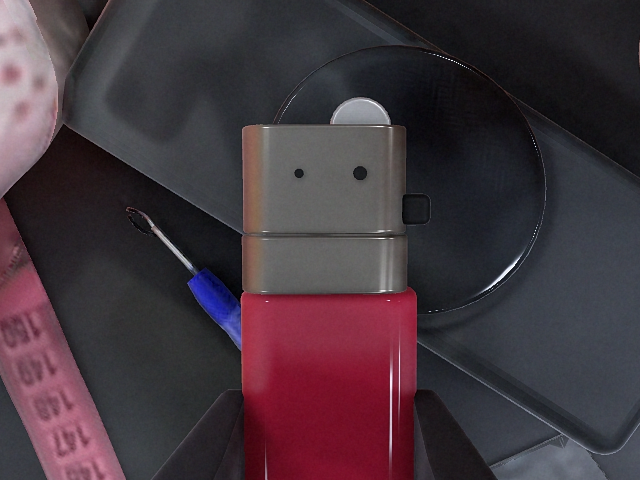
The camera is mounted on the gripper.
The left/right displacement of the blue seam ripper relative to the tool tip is 1 in to the left.
